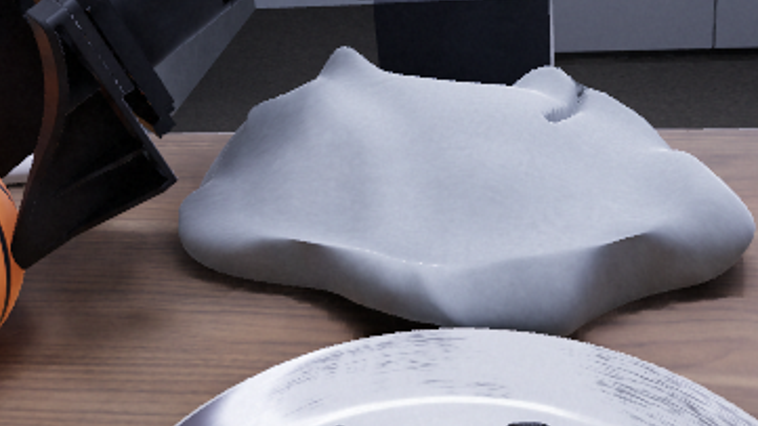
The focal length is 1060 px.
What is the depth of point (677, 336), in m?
0.444
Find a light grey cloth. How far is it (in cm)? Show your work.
Position in the image: (412, 213)
Endpoints: (210, 169), (753, 223)
Apparent size = √((753 − 210)² + (223 − 169)²) = 546 px
Actual size ≈ 26.5 cm
Distance from the camera = focal length × actual size / apparent size = 1060 × 26.5 / 546 = 51.4 cm
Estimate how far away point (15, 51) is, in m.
0.525
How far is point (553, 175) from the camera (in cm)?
47.4
